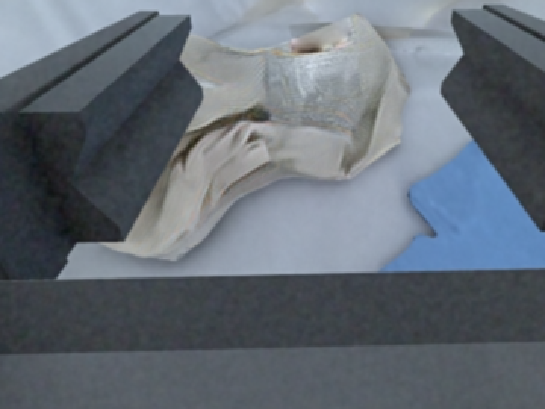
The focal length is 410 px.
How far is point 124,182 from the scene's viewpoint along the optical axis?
0.223ft

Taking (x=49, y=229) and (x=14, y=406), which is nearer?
(x=14, y=406)

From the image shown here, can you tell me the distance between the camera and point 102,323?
0.03m

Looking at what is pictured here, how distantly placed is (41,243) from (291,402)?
50mm

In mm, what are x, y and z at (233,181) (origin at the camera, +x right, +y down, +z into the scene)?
(-28, -21, 343)

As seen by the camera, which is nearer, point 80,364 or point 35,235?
point 80,364

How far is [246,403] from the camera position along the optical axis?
0.065 feet

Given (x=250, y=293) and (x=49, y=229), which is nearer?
(x=250, y=293)

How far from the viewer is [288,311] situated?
2.4cm

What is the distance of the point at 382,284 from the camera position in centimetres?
2.5

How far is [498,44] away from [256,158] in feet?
0.90

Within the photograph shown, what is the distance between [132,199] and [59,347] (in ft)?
0.15

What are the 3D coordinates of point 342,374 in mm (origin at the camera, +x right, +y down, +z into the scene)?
(4, 8, 20)

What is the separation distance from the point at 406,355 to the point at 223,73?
0.38m

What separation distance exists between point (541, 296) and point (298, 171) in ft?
1.10

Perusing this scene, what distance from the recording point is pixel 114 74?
2.47 inches

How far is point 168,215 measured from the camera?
315 mm

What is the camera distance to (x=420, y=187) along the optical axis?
0.34 meters

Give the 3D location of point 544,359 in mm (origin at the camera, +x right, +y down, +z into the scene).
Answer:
(13, 8, 20)

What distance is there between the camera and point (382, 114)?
0.37m
